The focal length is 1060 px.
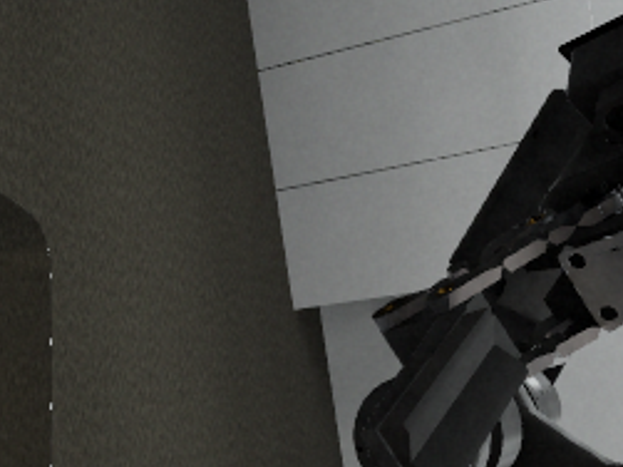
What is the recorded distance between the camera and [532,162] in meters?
0.508

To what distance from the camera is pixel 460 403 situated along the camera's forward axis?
0.928ft

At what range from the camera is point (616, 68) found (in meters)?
0.292

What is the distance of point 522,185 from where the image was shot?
0.509 m

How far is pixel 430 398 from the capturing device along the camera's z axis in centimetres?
26.9
